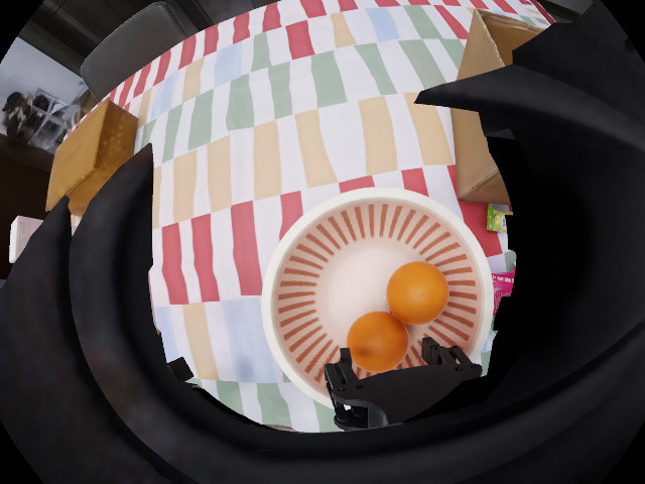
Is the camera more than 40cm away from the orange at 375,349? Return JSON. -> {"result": false}
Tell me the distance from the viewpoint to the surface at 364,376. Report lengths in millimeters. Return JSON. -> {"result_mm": 227}
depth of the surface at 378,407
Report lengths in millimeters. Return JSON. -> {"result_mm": 101}
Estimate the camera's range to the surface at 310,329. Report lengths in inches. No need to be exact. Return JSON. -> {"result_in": 10}
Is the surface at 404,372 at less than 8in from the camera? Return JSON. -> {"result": true}
